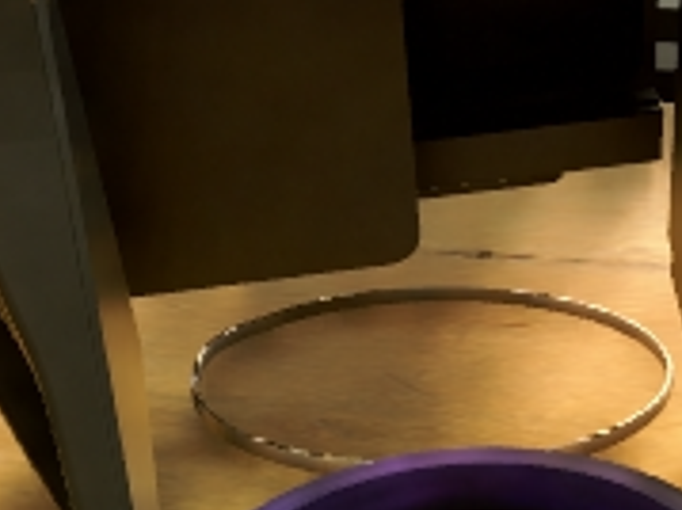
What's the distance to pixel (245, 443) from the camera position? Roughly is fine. 10 in
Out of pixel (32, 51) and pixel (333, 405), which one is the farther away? pixel (333, 405)
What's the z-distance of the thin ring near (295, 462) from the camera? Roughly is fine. 10 in
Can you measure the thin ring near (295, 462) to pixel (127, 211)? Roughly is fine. 2 in
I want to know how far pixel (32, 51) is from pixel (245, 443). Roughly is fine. 4 in
